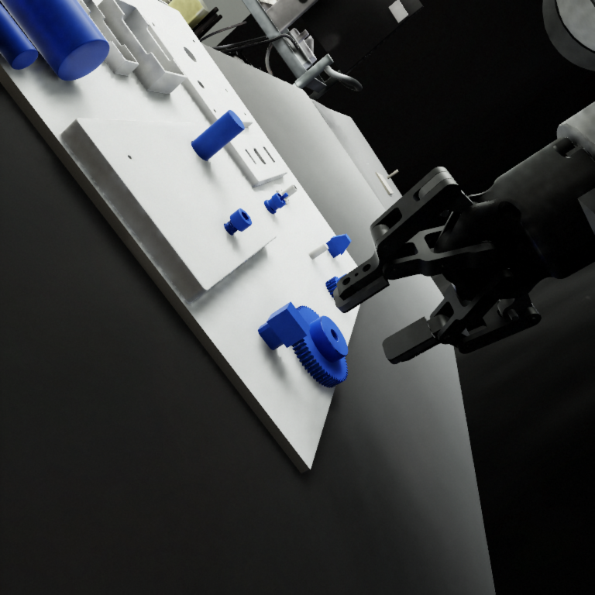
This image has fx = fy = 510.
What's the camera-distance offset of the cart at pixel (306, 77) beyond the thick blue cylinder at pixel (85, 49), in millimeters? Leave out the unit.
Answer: 1406
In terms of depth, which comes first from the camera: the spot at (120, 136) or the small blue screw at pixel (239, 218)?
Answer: spot at (120, 136)
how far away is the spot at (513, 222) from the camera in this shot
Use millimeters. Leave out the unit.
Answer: 303
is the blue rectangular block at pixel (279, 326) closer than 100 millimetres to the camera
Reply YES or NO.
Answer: NO
